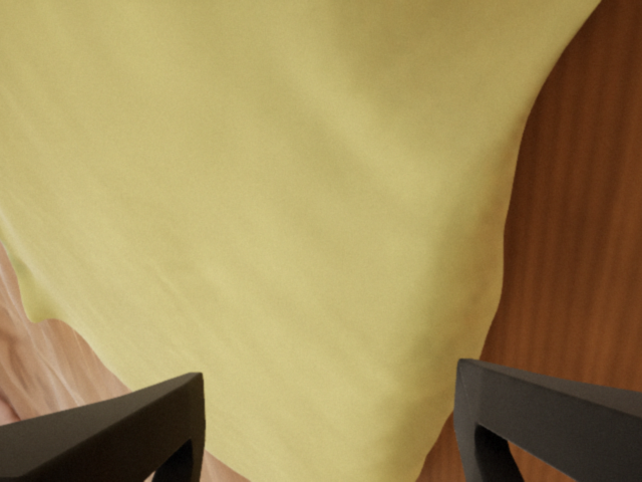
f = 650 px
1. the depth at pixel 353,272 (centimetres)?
Roughly 11.7 cm.
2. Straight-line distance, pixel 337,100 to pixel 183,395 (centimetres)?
Close to 5.2 cm.
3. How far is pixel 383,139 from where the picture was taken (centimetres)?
I'd say 9.4 cm.
